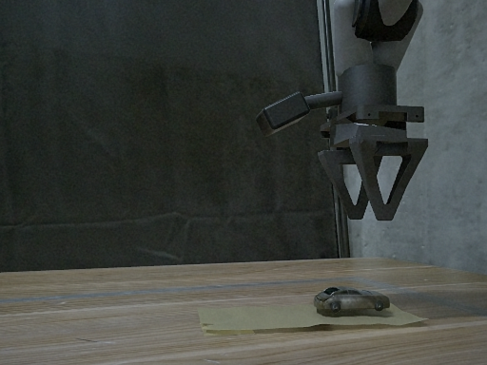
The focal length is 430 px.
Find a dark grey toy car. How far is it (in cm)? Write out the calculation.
Position in the image: (346, 295)
Opposite edges: (313, 299), (389, 299)
Size in the image = 389 - 313 = 76 px
Real size ≈ 7.3 cm
Depth = focal length × real size / size in the image = 430 × 7.3 / 76 = 41.3 cm
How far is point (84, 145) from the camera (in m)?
0.803
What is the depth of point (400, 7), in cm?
36.7
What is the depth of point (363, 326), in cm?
38.6
